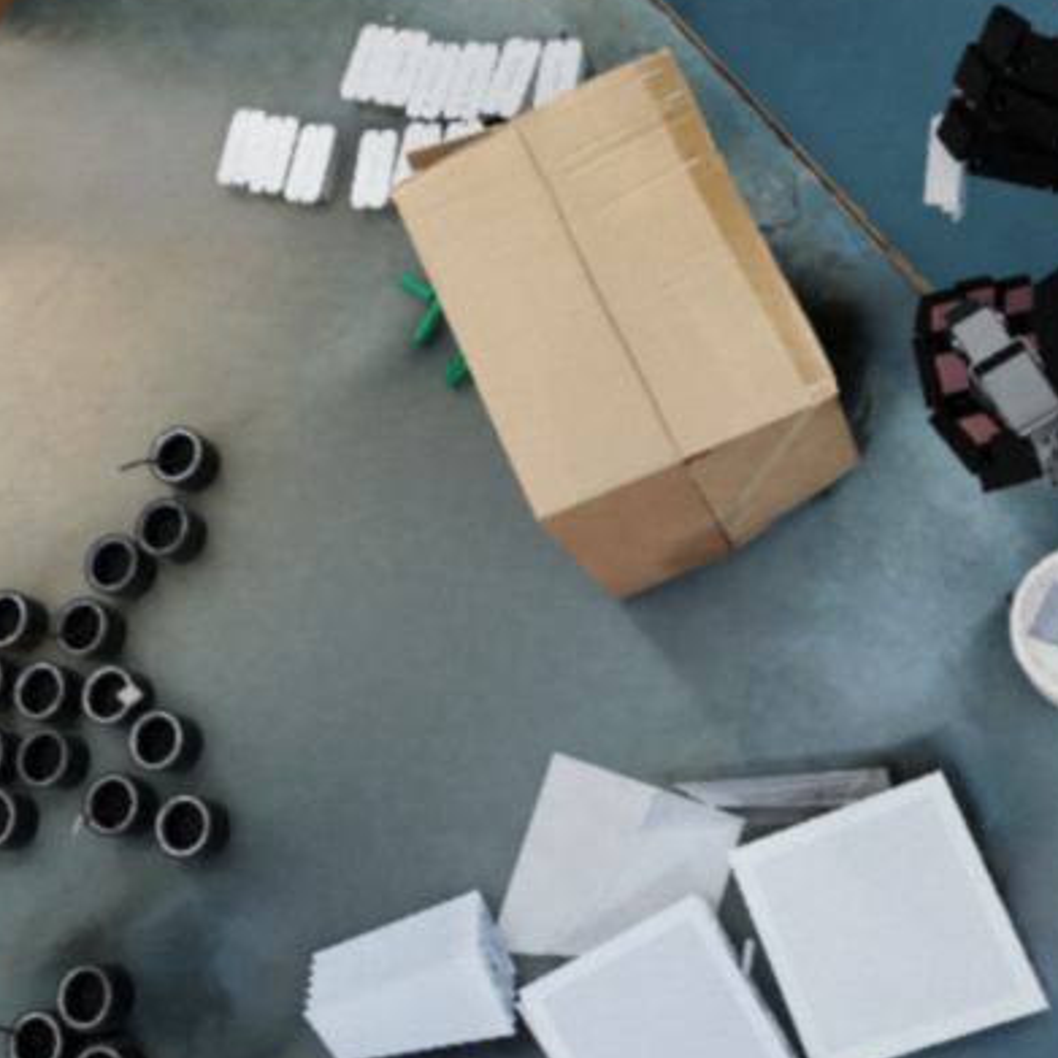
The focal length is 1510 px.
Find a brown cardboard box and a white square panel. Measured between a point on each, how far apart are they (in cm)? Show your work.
Brown cardboard box: pixel (621, 323), depth ≈ 109.3 cm
White square panel: pixel (872, 964), depth ≈ 115.2 cm
Offset in the image plane ≈ 52.3 cm
Depth offset = 115.2 - 109.3 = 5.9 cm
Straight-line distance = √(offset in the image plane² + depth offset²) = √(52.3² + 5.9²) = 52.6 cm
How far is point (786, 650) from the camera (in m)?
1.26
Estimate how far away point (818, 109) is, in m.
2.19
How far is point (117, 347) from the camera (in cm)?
157.2
